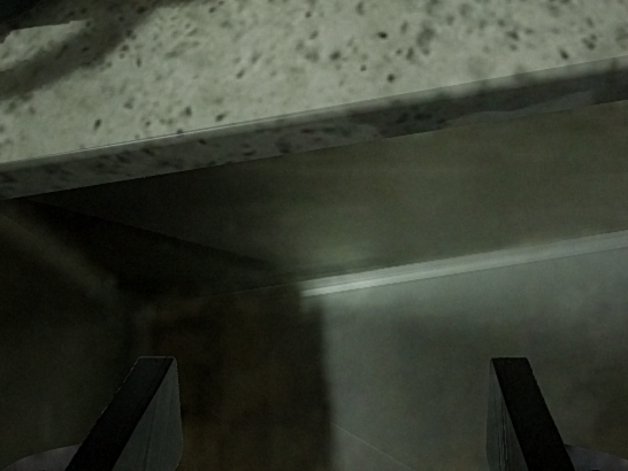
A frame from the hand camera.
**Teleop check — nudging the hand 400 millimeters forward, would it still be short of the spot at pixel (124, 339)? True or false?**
false

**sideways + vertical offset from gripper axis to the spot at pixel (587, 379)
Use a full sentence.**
Aligning the claw with the spot at pixel (587, 379) in the end effector's frame takes 105 millimeters to the right and 89 millimeters down.

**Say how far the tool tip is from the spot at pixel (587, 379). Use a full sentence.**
The straight-line distance between the gripper tips and the spot at pixel (587, 379) is 214 millimeters.

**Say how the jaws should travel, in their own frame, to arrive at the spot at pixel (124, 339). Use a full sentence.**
The TCP reaches the spot at pixel (124, 339) after a tool-frame translation of 110 millimeters to the left, 82 millimeters down and 190 millimeters forward.

